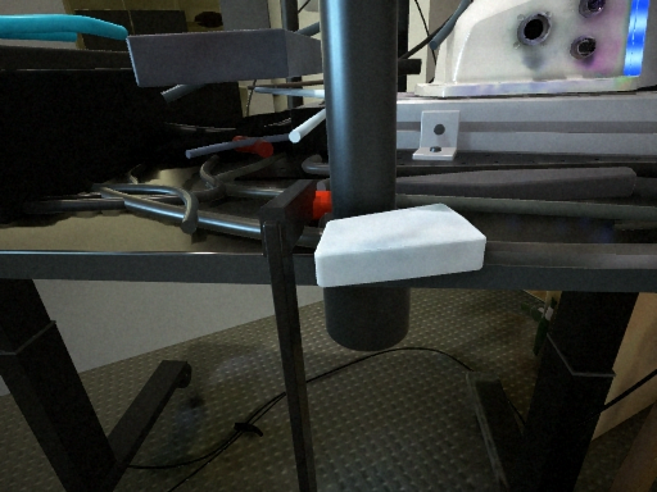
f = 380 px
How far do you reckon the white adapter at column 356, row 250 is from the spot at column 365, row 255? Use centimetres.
0.4 centimeters
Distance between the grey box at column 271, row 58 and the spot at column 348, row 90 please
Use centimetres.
10.3 centimeters
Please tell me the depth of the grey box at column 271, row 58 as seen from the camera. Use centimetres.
23.4 centimeters
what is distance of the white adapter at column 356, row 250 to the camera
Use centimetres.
14.1 centimeters
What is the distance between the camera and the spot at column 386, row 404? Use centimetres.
102.4 centimeters
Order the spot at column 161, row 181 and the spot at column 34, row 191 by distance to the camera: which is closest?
The spot at column 34, row 191
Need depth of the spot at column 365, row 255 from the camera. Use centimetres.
14.1 centimeters
